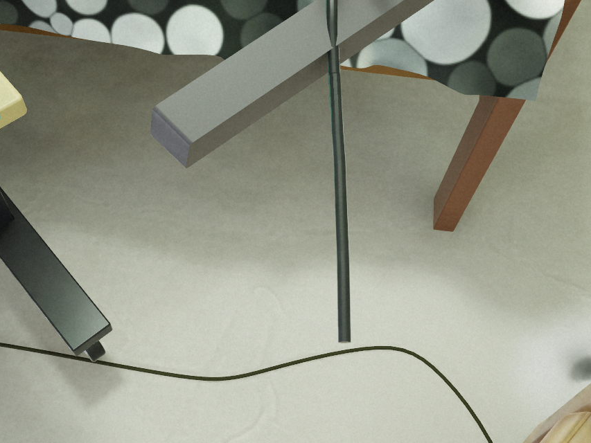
Say the depth of point (470, 186). In feet, please.
4.7
Which is further into the scene, point (267, 172) or point (5, 98)?
point (267, 172)
Looking at this photo, what's the depth of point (504, 187) in feet?
5.5
What's the depth of point (440, 282) in this frame in feet?
5.1
